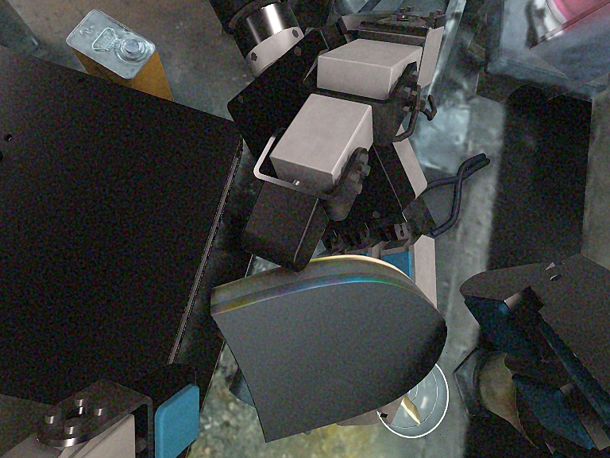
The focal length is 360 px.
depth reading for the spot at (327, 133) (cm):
13.4
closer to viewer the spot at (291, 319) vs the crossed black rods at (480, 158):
spot at (291, 319)
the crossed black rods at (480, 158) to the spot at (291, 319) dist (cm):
41.0
